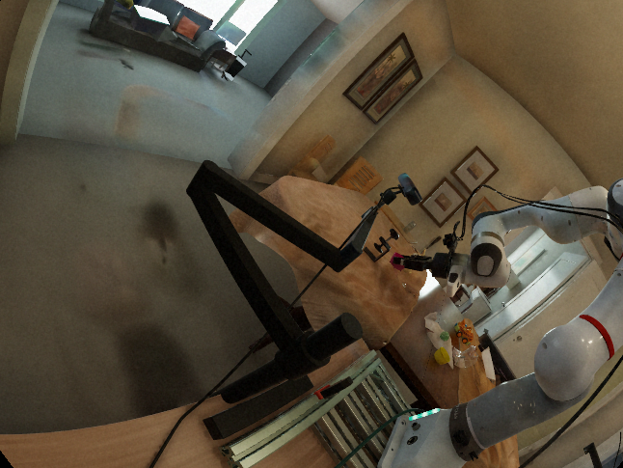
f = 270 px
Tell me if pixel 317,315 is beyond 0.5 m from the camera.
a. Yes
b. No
a
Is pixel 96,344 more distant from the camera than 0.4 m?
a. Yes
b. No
a
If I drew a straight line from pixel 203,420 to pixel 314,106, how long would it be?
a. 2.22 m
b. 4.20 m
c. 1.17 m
a
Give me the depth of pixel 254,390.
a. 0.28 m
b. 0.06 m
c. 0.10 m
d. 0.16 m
a
